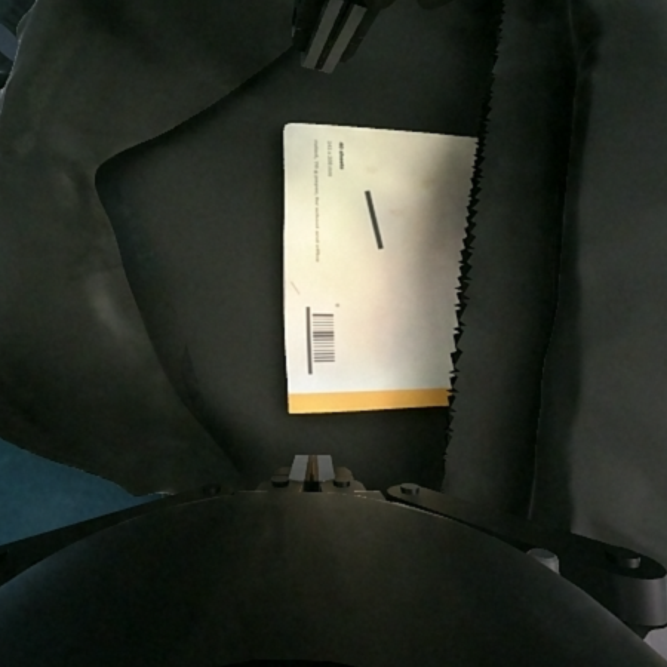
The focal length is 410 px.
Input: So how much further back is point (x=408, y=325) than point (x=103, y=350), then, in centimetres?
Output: 4cm.
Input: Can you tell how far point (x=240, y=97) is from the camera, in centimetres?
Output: 20cm.
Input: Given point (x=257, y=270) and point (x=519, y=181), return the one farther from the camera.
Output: Point (x=257, y=270).
